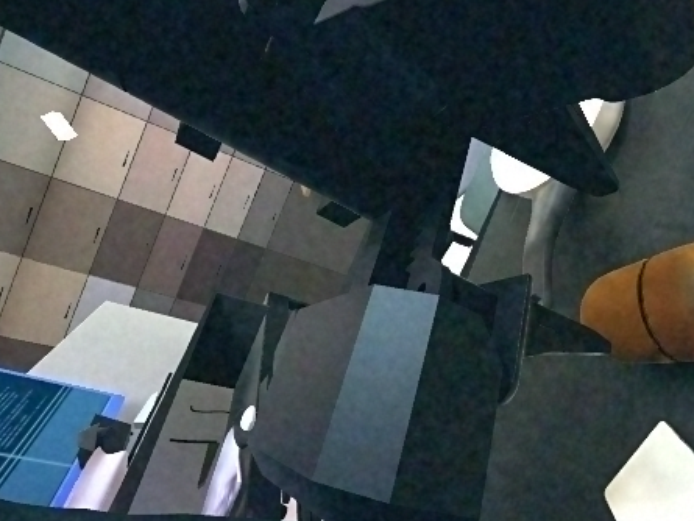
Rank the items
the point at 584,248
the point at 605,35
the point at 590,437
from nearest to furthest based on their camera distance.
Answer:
1. the point at 605,35
2. the point at 590,437
3. the point at 584,248

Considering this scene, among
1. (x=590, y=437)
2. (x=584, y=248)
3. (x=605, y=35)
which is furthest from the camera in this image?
(x=584, y=248)

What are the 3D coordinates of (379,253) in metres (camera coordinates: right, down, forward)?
(0.010, -0.002, 0.103)

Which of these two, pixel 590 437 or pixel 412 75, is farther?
pixel 590 437

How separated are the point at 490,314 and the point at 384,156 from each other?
4.2cm

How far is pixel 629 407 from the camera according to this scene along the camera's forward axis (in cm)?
17.5

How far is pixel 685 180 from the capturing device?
0.178 meters

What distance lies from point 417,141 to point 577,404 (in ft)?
0.632

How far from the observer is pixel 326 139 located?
0.094 meters

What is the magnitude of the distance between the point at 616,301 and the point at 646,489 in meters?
0.079

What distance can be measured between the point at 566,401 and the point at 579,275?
0.073m

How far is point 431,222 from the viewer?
0.100 meters

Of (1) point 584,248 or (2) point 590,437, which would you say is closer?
(2) point 590,437

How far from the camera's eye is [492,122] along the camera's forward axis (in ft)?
0.239

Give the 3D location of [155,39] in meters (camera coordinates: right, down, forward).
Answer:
(-0.033, -0.041, 0.085)

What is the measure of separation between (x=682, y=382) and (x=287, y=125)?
0.604ft

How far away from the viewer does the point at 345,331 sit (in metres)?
0.084

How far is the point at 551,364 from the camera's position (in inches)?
9.11

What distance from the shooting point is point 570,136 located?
0.142 meters

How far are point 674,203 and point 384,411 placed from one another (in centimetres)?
20.0

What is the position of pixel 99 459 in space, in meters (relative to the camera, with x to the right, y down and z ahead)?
(-0.420, 0.353, 0.904)

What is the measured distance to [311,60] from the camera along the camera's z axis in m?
0.074

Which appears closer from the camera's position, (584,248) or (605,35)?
(605,35)
